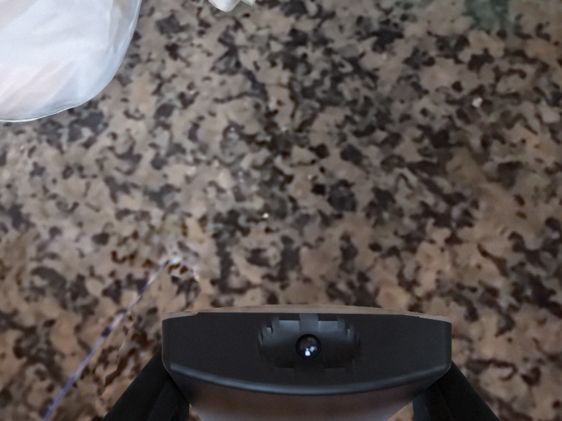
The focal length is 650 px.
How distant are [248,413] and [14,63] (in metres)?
0.266

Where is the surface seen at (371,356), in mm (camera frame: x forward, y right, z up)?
(103, 14, -23)

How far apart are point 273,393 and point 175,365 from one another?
0.016 m

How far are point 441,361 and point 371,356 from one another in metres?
0.011

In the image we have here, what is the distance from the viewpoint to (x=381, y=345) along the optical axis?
0.103 metres

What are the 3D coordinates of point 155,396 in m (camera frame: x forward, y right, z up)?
(0.112, -0.021, -0.032)

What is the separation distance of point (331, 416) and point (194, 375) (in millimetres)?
35

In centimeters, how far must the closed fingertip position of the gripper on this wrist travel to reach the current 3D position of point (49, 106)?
29.5

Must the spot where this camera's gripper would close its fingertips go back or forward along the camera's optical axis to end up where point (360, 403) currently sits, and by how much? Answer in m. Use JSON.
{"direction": "back", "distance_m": 0.027}

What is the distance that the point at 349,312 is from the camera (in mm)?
104

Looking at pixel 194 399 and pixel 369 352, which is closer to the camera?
pixel 369 352

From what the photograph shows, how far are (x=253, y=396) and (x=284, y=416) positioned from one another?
20 mm

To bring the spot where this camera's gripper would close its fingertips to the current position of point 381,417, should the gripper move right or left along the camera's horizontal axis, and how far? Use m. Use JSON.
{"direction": "right", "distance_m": 0.018}

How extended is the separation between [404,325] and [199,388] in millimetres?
36

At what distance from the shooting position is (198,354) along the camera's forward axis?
0.337ft

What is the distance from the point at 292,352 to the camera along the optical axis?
0.341 feet

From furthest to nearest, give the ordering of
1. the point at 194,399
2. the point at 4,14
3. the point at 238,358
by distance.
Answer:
the point at 4,14, the point at 194,399, the point at 238,358

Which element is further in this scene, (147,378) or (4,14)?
(4,14)

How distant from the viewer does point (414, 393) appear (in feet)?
0.384

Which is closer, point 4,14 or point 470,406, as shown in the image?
point 470,406

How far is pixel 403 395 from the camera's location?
0.379 feet

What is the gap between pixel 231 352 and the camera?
0.103 meters

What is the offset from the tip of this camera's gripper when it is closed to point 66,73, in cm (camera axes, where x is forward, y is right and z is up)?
(21.8, -12.1, 10.5)

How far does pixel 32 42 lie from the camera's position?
0.303 m

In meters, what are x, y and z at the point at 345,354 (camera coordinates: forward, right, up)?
(0.104, 0.010, -0.023)

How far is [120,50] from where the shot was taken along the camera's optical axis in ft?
1.242

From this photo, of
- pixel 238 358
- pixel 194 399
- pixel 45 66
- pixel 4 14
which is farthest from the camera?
pixel 45 66
